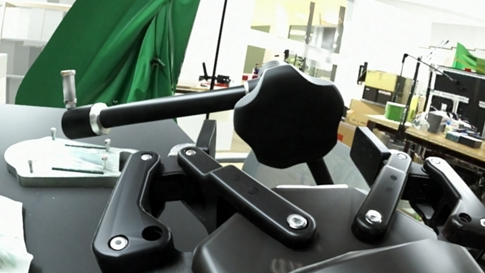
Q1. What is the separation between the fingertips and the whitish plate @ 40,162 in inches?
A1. 17.0 inches.

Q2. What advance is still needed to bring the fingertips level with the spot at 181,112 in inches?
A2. 2.1 inches.

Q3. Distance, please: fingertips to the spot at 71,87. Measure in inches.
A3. 8.2 inches.

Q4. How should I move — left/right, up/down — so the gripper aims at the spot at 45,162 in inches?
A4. 14.6 inches to the left and 5.9 inches down.

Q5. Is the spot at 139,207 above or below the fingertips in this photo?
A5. Below.

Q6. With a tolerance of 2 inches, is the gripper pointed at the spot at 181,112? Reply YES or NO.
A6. NO.

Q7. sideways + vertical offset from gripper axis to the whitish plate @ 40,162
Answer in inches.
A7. 14.8 inches to the left and 5.8 inches down.

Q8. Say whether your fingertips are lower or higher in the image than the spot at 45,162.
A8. Higher.

